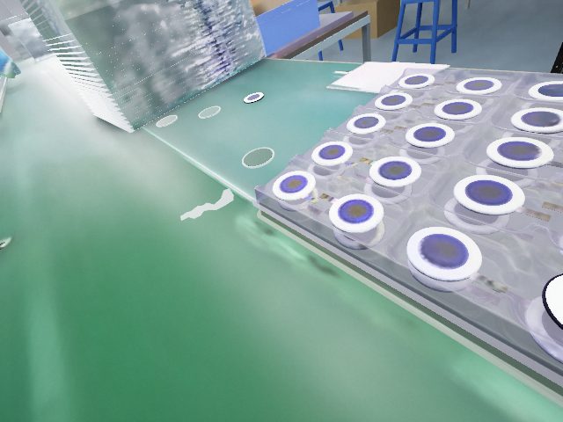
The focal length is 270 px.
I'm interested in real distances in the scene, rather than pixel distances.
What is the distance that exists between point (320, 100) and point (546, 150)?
31.8cm

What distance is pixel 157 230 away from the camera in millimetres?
321

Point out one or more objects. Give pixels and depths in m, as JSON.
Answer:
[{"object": "clear plastic pocket tray", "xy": [522, 267], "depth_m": 0.159}, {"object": "white-rimmed disc", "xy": [516, 156], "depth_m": 0.217}]

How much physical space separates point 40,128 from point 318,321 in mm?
1019

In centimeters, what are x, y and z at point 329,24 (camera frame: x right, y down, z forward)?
(22.2, -86.4, 125.8)

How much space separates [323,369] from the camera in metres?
0.175

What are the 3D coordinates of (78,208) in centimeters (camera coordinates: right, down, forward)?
(-30.3, -0.3, 40.6)

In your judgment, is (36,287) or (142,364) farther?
(36,287)

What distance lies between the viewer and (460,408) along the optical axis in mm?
146

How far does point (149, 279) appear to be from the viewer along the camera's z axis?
0.269 metres

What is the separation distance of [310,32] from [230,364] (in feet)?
4.599

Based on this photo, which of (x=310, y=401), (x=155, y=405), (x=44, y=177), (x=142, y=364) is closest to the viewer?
(x=310, y=401)

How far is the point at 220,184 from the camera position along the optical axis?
1.174ft

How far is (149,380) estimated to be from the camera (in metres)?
0.198

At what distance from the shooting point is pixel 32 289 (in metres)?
0.302

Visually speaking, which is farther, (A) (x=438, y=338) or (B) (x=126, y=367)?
(B) (x=126, y=367)

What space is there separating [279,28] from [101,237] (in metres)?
1.152

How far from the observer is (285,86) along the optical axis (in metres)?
0.551
